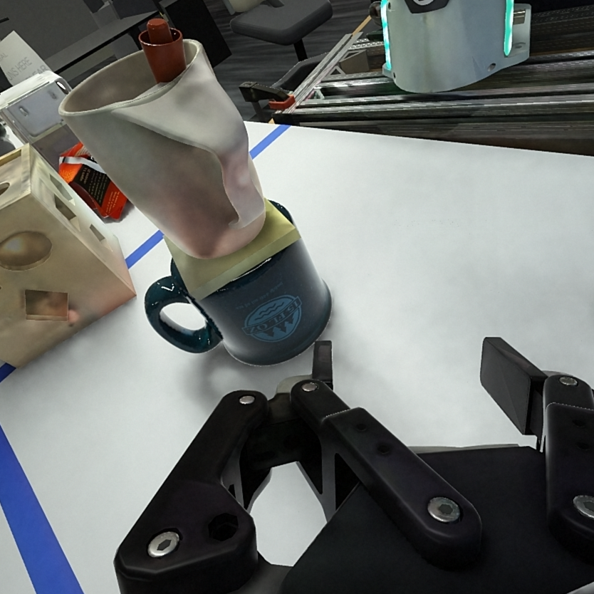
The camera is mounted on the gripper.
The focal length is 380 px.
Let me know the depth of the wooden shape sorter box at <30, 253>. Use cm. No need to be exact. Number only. 48
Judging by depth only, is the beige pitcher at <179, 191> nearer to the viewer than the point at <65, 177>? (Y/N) Y
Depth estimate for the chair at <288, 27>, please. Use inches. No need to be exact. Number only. 63
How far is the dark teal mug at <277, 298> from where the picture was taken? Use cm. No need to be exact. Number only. 26
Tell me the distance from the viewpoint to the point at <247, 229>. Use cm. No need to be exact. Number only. 24
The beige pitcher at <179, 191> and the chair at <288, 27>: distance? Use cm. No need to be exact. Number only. 176
